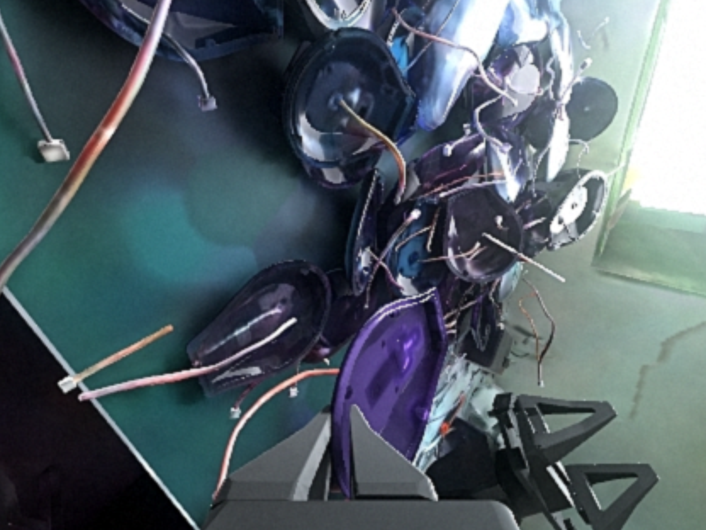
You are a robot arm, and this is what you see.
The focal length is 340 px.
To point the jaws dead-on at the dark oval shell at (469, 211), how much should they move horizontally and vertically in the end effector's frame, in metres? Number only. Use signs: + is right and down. 0.136, -0.077
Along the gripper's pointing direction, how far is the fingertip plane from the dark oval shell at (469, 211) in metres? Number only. 0.251
